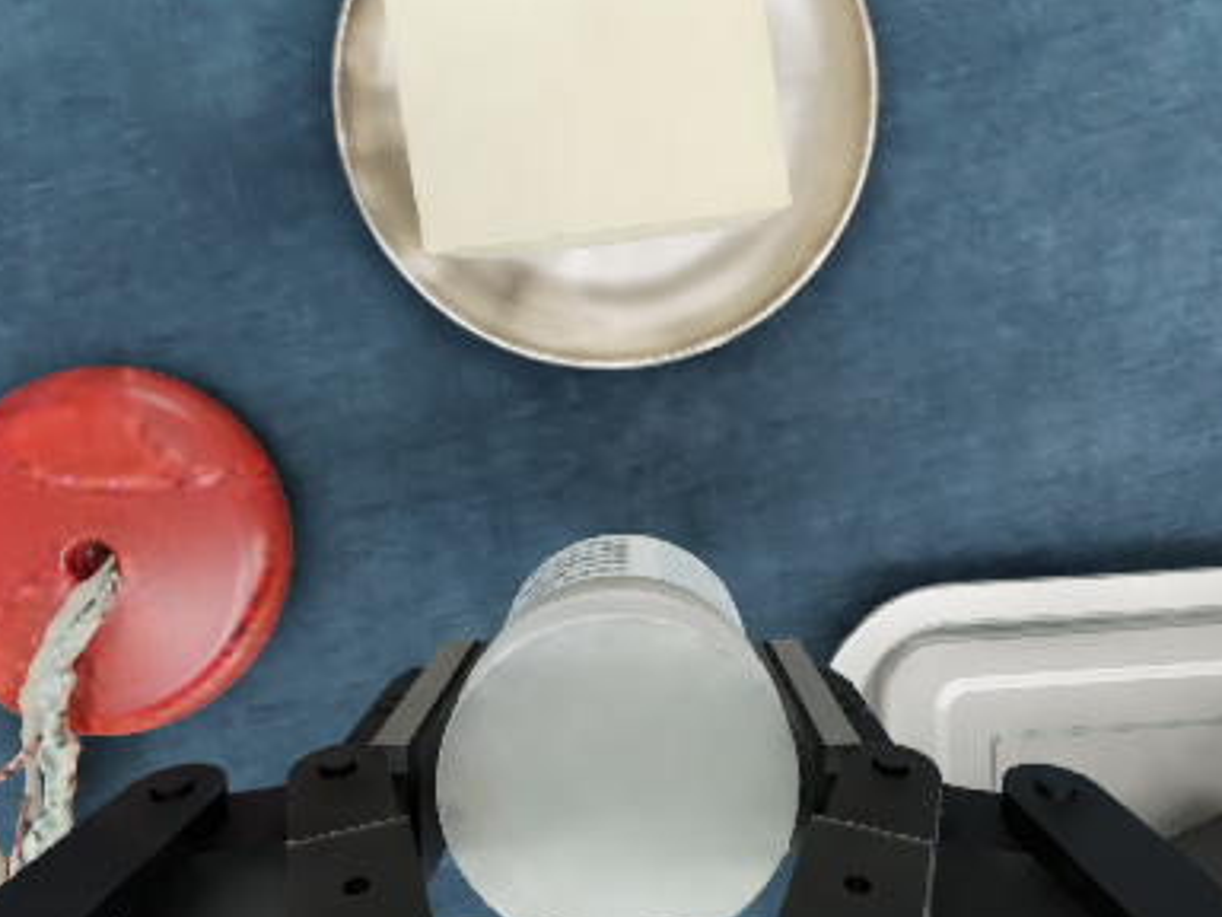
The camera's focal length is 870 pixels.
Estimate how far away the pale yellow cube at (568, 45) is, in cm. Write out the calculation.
Real size ≈ 7.0 cm
Edges: (394, 69), (766, 18)
Apparent size = sqrt((766 - 394)^2 + (69 - 18)^2) = 375 px
Depth = focal length * real size / apparent size = 870 * 7.0 / 375 = 16.2 cm
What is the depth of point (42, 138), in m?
0.231
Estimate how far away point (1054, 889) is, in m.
0.101
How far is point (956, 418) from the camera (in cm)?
24.2
